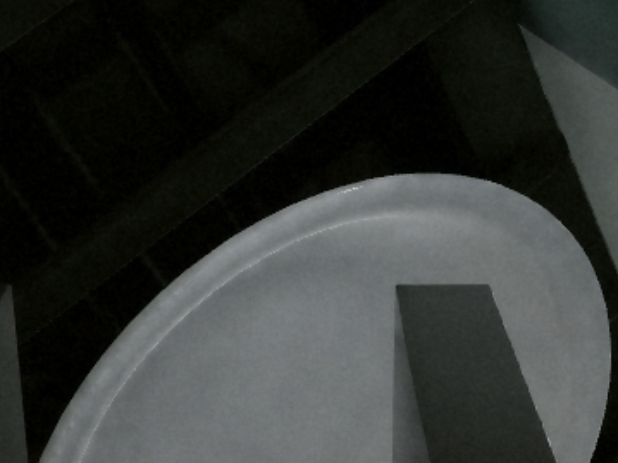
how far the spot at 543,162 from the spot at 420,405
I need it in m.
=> Around 0.231 metres.
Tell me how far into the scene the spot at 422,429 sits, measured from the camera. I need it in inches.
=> I'd say 2.8 inches.
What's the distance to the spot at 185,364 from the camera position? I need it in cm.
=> About 26.5 centimetres.
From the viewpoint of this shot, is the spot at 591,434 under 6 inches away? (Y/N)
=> N
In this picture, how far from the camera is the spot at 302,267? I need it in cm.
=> Around 26.9 centimetres.
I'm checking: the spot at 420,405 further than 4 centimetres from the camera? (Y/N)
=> Y
